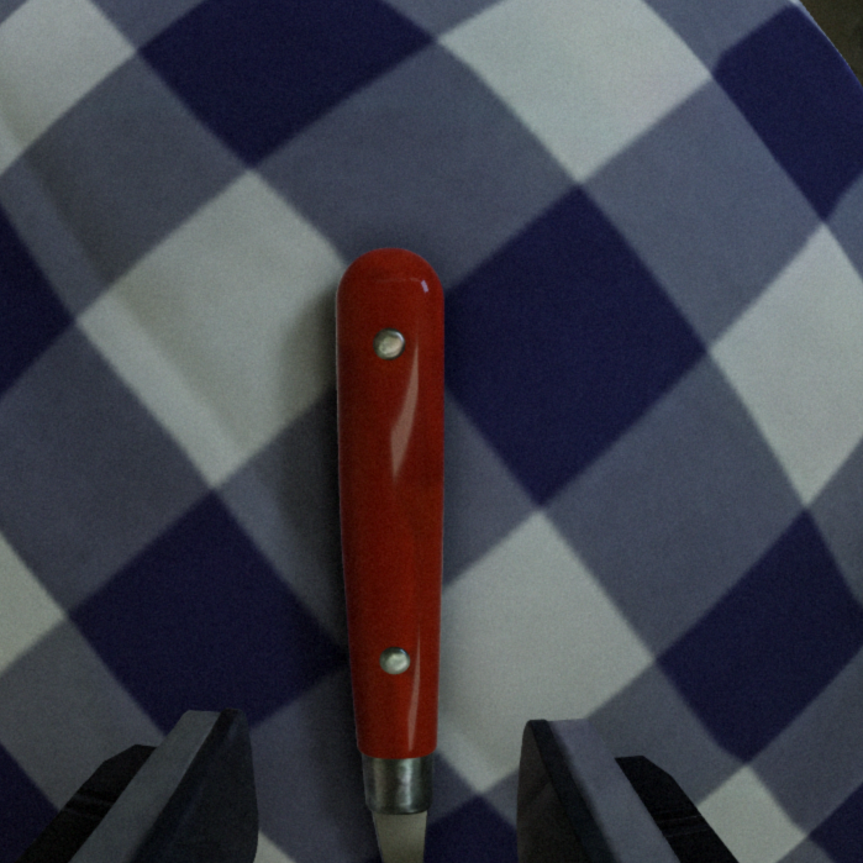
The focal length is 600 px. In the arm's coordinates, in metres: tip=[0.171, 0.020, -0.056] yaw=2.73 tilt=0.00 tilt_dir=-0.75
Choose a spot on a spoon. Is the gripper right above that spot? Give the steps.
Spoon: at (379, 531)
Going straight down, the gripper lands at: (390, 681)
Error right in the image ≈ -0.001 m
Error up in the image ≈ 0.026 m
Image right, in the arm's axes = (cos(yaw), sin(yaw)) = (cos(2.73), sin(2.73)) = (-0.916, 0.400)
Image up, in the arm's axes = (-sin(yaw), cos(yaw)) = (-0.400, -0.916)
Move = error right × image right + error up × image up = -0.001 × (-0.916, 0.400) + 0.026 × (-0.400, -0.916) = (-0.009, -0.024) m
Goal = tip + move = (0.171, 0.020) + (-0.009, -0.024) = (0.162, -0.004) m
Distance to move = √((-0.009)² + (-0.024)²) = 0.026 m
Lined up (within 0.02 m)? 0.026 ≥ 0.02, so no
